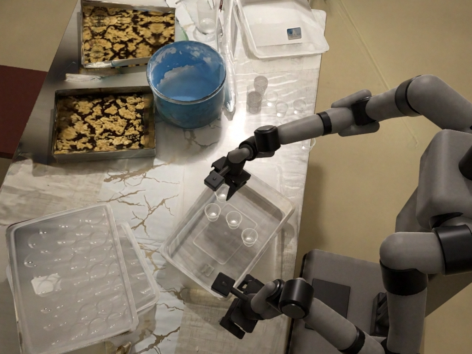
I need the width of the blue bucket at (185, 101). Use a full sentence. The real-world width of the blue bucket at (185, 101) is close to 0.8 ft.
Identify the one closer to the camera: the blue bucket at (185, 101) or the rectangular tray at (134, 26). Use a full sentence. Of the blue bucket at (185, 101) and the rectangular tray at (134, 26), the camera is closer to the blue bucket.
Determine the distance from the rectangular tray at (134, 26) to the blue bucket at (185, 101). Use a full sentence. The segment joining the rectangular tray at (134, 26) and the blue bucket at (185, 101) has a length of 1.7 ft.
